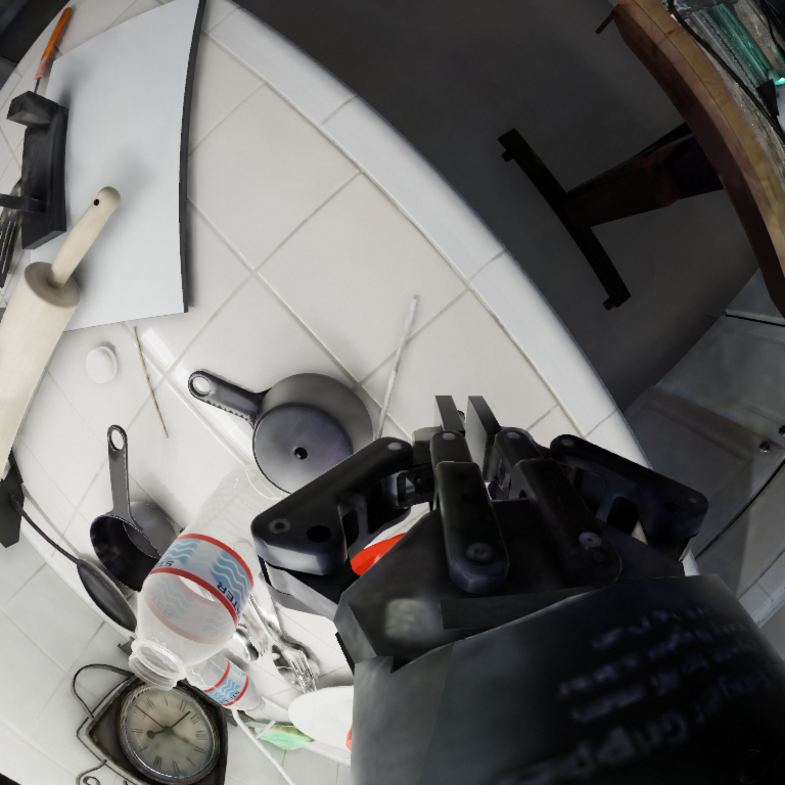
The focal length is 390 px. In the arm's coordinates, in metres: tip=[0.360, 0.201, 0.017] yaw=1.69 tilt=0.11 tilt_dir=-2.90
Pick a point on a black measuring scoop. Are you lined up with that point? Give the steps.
Black measuring scoop: pixel (297, 409)
Spot straight below the gripper: (435, 369)
Offset right in the picture ≈ -0.090 m
Offset up in the picture ≈ -0.017 m
Picture right, in the arm's axes = (cos(yaw), sin(yaw)) = (cos(1.69), sin(1.69)) = (-0.119, 0.993)
Picture up, in the arm's axes = (-sin(yaw), cos(yaw)) = (-0.993, -0.119)
Move = offset right × picture right + offset up × picture up = -0.090 × (-0.119, 0.993) + (-0.017) × (-0.993, -0.119) = (0.028, -0.087) m
Target = tip + move = (0.360, 0.201) + (0.028, -0.087) = (0.388, 0.114) m
Length of the move = √(0.028² + (-0.087)²) = 0.091 m
Lined up (within 0.02 m)? 0.091 ≥ 0.02, so no
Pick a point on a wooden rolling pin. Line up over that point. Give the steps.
Wooden rolling pin: pixel (45, 286)
Spot straight below the gripper: (435, 369)
Offset right in the picture ≈ -0.293 m
Offset up in the picture ≈ 0.079 m
Picture right, in the arm's axes = (cos(yaw), sin(yaw)) = (cos(1.69), sin(1.69)) = (-0.119, 0.993)
Picture up, in the arm's axes = (-sin(yaw), cos(yaw)) = (-0.993, -0.119)
Move = offset right × picture right + offset up × picture up = -0.293 × (-0.119, 0.993) + 0.079 × (-0.993, -0.119) = (-0.044, -0.300) m
Target = tip + move = (0.360, 0.201) + (-0.044, -0.300) = (0.316, -0.099) m
Length of the move = √((-0.044)² + (-0.300)²) = 0.303 m
Lined up before the move (within 0.02 m)? 0.303 ≥ 0.02, so no
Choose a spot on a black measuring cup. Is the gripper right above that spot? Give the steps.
Black measuring cup: pixel (139, 550)
Spot straight below the gripper: (435, 369)
Offset right in the picture ≈ -0.292 m
Offset up in the picture ≈ -0.187 m
Picture right, in the arm's axes = (cos(yaw), sin(yaw)) = (cos(1.69), sin(1.69)) = (-0.119, 0.993)
Picture up, in the arm's axes = (-sin(yaw), cos(yaw)) = (-0.993, -0.119)
Move = offset right × picture right + offset up × picture up = -0.292 × (-0.119, 0.993) + (-0.187) × (-0.993, -0.119) = (0.220, -0.268) m
Target = tip + move = (0.360, 0.201) + (0.220, -0.268) = (0.580, -0.067) m
Length of the move = √(0.220² + (-0.268)²) = 0.347 m
Lined up (within 0.02 m)? 0.347 ≥ 0.02, so no
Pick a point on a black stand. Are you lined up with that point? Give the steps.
Black stand: pixel (48, 223)
Spot straight below the gripper: (435, 369)
Offset right in the picture ≈ -0.318 m
Offset up in the picture ≈ 0.137 m
Picture right, in the arm's axes = (cos(yaw), sin(yaw)) = (cos(1.69), sin(1.69)) = (-0.119, 0.993)
Picture up, in the arm's axes = (-sin(yaw), cos(yaw)) = (-0.993, -0.119)
Move = offset right × picture right + offset up × picture up = -0.318 × (-0.119, 0.993) + 0.137 × (-0.993, -0.119) = (-0.098, -0.332) m
Target = tip + move = (0.360, 0.201) + (-0.098, -0.332) = (0.262, -0.131) m
Length of the move = √((-0.098)² + (-0.332)²) = 0.346 m
Lined up (within 0.02 m)? 0.346 ≥ 0.02, so no
